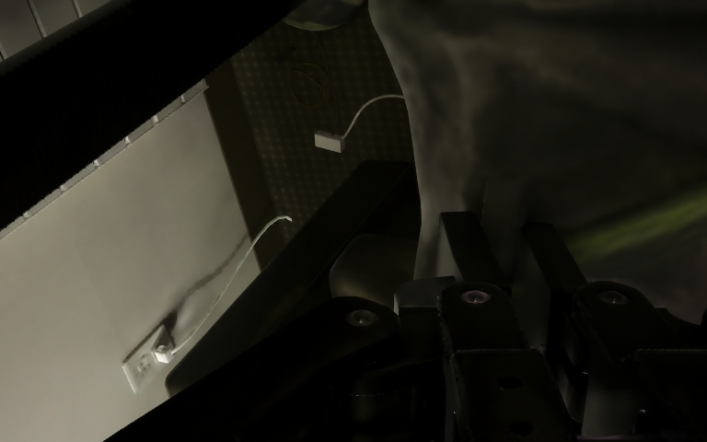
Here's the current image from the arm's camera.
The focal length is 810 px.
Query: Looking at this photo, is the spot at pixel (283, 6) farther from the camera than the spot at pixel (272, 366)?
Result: Yes
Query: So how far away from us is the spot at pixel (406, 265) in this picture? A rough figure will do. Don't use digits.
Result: One hundred seventeen centimetres
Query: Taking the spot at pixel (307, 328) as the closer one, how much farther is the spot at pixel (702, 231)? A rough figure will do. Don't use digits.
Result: Four centimetres
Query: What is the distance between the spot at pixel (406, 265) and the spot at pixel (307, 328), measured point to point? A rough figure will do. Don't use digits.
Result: One hundred six centimetres
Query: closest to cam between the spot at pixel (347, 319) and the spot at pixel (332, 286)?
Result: The spot at pixel (347, 319)
